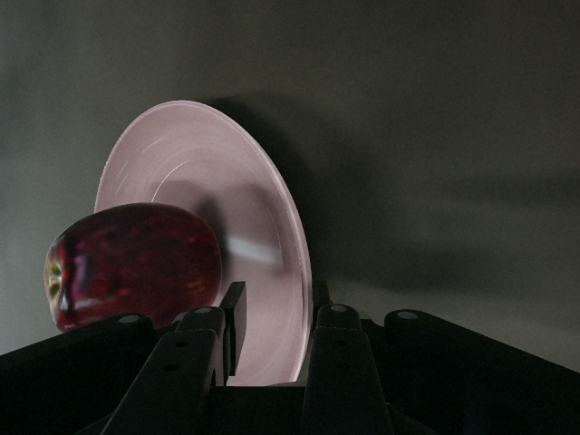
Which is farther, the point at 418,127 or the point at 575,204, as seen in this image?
the point at 418,127

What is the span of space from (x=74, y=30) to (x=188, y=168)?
9.06 inches

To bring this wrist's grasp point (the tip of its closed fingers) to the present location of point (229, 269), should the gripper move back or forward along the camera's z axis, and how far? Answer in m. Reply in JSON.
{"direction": "forward", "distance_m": 0.056}

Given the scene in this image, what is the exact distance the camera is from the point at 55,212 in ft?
1.203

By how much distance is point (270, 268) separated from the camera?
0.572ft

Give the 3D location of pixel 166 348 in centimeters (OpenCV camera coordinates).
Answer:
(-2.4, 2.5, 6.1)

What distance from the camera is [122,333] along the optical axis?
0.079 meters

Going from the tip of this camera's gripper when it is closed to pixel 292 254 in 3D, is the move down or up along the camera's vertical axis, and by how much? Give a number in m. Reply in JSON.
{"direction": "up", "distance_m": 0.018}

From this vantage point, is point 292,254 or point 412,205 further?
point 292,254

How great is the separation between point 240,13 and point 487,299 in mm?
193

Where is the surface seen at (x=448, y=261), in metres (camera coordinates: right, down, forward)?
(0.064, 0.018, 0.129)

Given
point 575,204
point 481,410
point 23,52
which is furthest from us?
point 23,52

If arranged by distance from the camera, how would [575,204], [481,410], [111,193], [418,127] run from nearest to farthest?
[481,410]
[575,204]
[418,127]
[111,193]

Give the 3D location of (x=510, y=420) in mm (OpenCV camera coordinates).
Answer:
(48, 44, 69)

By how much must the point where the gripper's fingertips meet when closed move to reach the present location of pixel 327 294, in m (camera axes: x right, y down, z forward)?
(0.019, -0.009, -0.024)

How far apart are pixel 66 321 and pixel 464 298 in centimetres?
16.5

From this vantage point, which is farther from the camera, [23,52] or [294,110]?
[23,52]

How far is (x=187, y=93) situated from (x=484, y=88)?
0.580 feet

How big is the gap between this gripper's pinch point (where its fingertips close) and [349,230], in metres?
0.048

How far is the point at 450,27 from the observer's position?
0.124 meters

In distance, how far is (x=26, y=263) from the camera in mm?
439

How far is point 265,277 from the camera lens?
177mm

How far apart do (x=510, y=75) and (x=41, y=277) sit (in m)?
0.512

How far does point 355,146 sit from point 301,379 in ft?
0.418

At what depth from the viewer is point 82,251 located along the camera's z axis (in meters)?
0.139

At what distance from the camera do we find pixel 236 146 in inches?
6.91

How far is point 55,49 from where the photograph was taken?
0.340m
